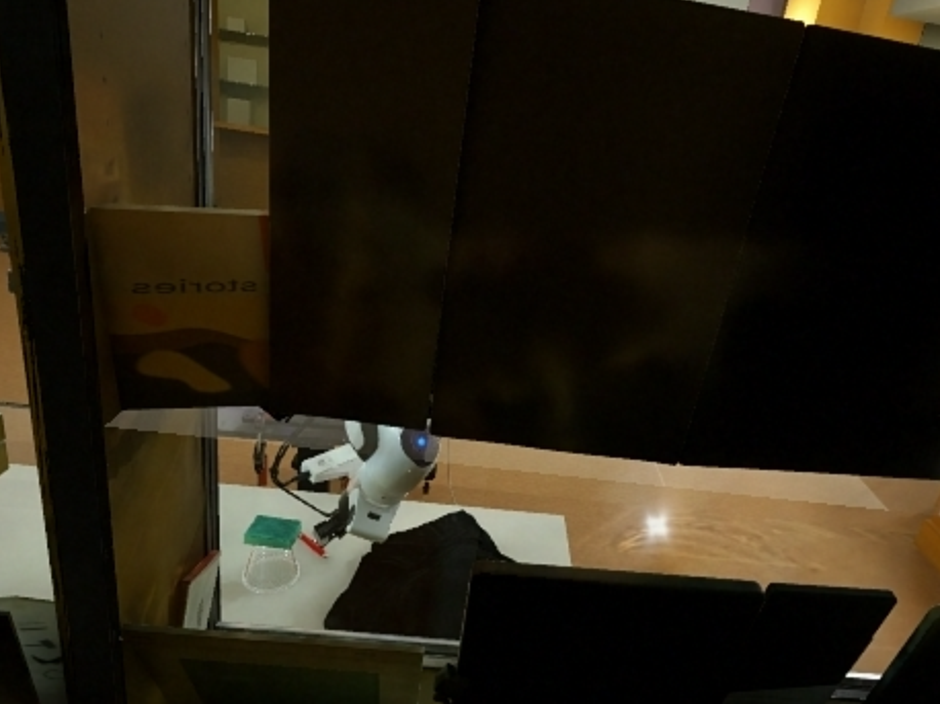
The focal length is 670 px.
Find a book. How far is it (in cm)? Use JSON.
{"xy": [193, 271], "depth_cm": 55.4}
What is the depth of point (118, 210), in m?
0.52
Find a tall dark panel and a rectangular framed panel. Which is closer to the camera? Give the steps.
Tall dark panel: pixel (331, 163), depth ≈ 52.0 cm
Rectangular framed panel: pixel (393, 670), depth ≈ 71.3 cm
Depths: 52.0 < 71.3
Answer: tall dark panel
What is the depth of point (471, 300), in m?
0.58
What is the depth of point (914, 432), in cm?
68.0
